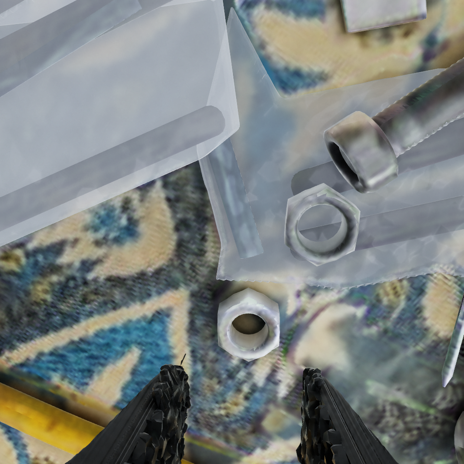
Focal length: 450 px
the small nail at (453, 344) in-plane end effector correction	Right 0.05 meters, up 0.00 meters.
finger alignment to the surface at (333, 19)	Right 0.02 meters, up 0.07 meters.
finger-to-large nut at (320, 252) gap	0.03 meters.
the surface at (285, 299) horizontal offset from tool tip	Right 0.01 meters.
